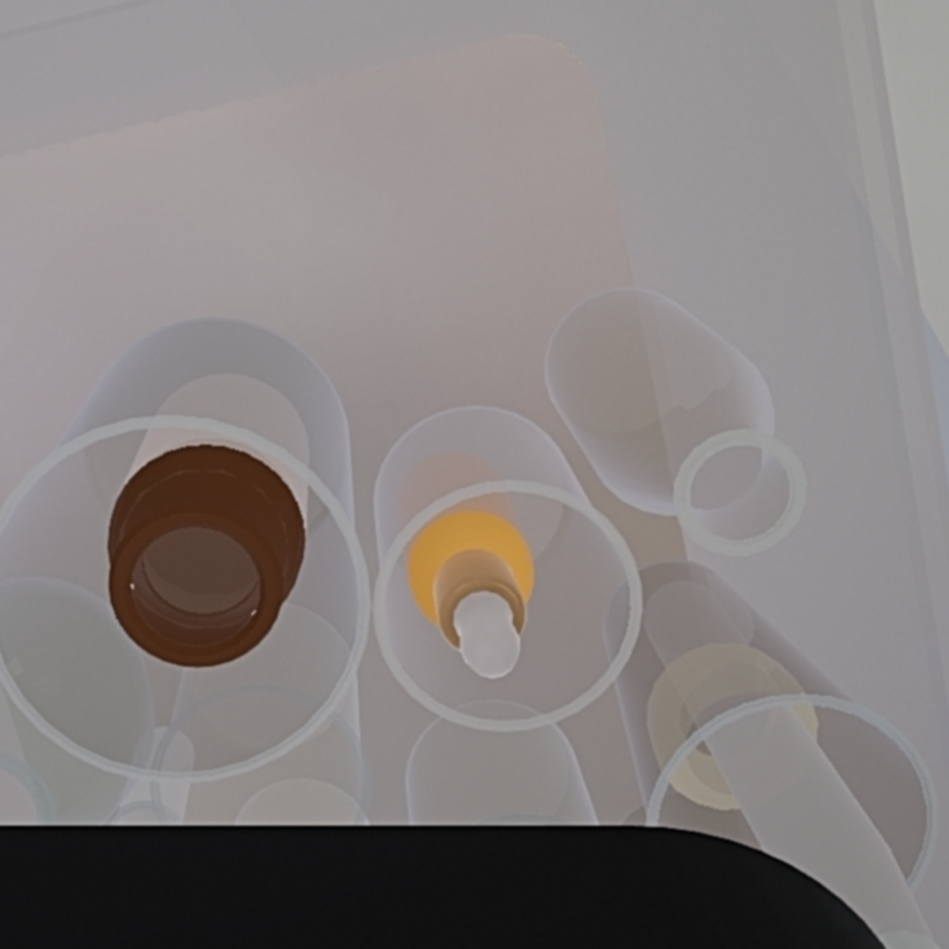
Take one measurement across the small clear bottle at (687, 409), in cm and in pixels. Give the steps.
True size ~ 3.9 cm
Edges: (619, 497), (735, 348)
Size in the image = sqrt((735 - 619)**2 + (497 - 348)**2) = 189 px
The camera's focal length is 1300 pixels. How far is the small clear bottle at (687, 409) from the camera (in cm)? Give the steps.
Distance from the camera = focal length * true size / size in the image = 1300 * 3.9 / 189 = 26.8 cm
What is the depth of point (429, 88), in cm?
31.5
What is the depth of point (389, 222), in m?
0.32
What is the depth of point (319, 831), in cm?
2.4
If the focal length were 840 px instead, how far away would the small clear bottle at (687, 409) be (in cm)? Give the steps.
Distance from the camera = focal length * true size / size in the image = 840 * 3.9 / 189 = 17.3 cm
